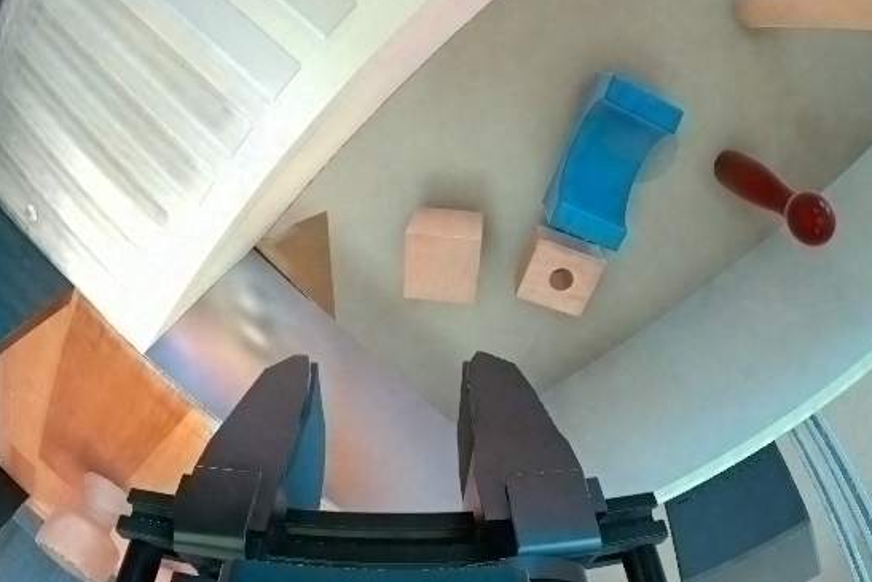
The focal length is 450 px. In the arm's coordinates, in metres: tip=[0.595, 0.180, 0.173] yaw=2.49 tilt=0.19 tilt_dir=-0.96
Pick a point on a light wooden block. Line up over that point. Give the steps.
Light wooden block: at (432, 246)
Going straight down, the gripper lands at: (431, 251)
Offset right in the picture ≈ 0.001 m
Offset up in the picture ≈ 0.002 m
Picture right, in the arm's axes = (cos(yaw), sin(yaw)) = (cos(2.49), sin(2.49)) = (-0.795, 0.606)
Picture up, in the arm's axes = (-sin(yaw), cos(yaw)) = (-0.606, -0.795)
Move = offset right * picture right + offset up * picture up = 0.001 * (-0.795, 0.606) + 0.002 * (-0.606, -0.795) = (-0.002, -0.001) m
Goal = tip + move = (0.595, 0.180) + (-0.002, -0.001) = (0.593, 0.179) m
Length of the move = sqrt((-0.002)^2 + (-0.001)^2) = 0.002 m
Lined up already (within 0.02 m)? 0.002 < 0.02, so yes
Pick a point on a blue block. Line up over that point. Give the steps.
Blue block: at (597, 204)
Going straight down, the gripper lands at: (431, 251)
Offset right in the picture ≈ 0.061 m
Offset up in the picture ≈ 0.022 m
Picture right, in the arm's axes = (cos(yaw), sin(yaw)) = (cos(2.49), sin(2.49)) = (-0.795, 0.606)
Picture up, in the arm's axes = (-sin(yaw), cos(yaw)) = (-0.606, -0.795)
Move = offset right * picture right + offset up * picture up = 0.061 * (-0.795, 0.606) + 0.022 * (-0.606, -0.795) = (-0.062, 0.019) m
Goal = tip + move = (0.595, 0.180) + (-0.062, 0.019) = (0.533, 0.199) m
Length of the move = sqrt((-0.062)^2 + 0.019^2) = 0.065 m
Lined up already (within 0.02 m)? 0.065 >= 0.02, so no
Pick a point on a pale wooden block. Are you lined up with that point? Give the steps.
Pale wooden block: at (587, 259)
Going straight down, the gripper lands at: (431, 251)
Offset right in the picture ≈ 0.063 m
Offset up in the picture ≈ -0.002 m
Picture right, in the arm's axes = (cos(yaw), sin(yaw)) = (cos(2.49), sin(2.49)) = (-0.795, 0.606)
Picture up, in the arm's axes = (-sin(yaw), cos(yaw)) = (-0.606, -0.795)
Move = offset right * picture right + offset up * picture up = 0.063 * (-0.795, 0.606) + (-0.002) * (-0.606, -0.795) = (-0.049, 0.040) m
Goal = tip + move = (0.595, 0.180) + (-0.049, 0.040) = (0.546, 0.220) m
Length of the move = sqrt((-0.049)^2 + 0.040^2) = 0.063 m
Lined up (within 0.02 m)? 0.063 >= 0.02, so no
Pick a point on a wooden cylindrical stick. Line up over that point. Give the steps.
Wooden cylindrical stick: at (780, 3)
Going straight down, the gripper lands at: (431, 251)
Offset right in the picture ≈ 0.121 m
Offset up in the picture ≈ 0.112 m
Picture right, in the arm's axes = (cos(yaw), sin(yaw)) = (cos(2.49), sin(2.49)) = (-0.795, 0.606)
Picture up, in the arm's axes = (-sin(yaw), cos(yaw)) = (-0.606, -0.795)
Move = offset right * picture right + offset up * picture up = 0.121 * (-0.795, 0.606) + 0.112 * (-0.606, -0.795) = (-0.164, -0.016) m
Goal = tip + move = (0.595, 0.180) + (-0.164, -0.016) = (0.431, 0.164) m
Length of the move = sqrt((-0.164)^2 + (-0.016)^2) = 0.165 m
Lined up already (within 0.02 m)? 0.165 >= 0.02, so no
